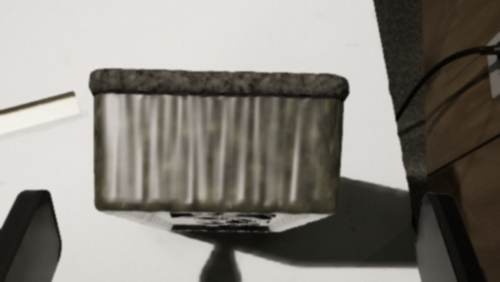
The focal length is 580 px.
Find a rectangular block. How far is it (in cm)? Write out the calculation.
Position in the image: (166, 156)
Opposite edges: (93, 148), (341, 154)
Apparent size = sqrt((341 - 93)^2 + (154 - 148)^2) = 248 px
True size: about 4.9 cm
Distance from the camera = focal length * true size / apparent size = 580 * 4.9 / 248 = 11.5 cm
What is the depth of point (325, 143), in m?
0.12
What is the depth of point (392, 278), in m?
0.23
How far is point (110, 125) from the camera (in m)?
0.11
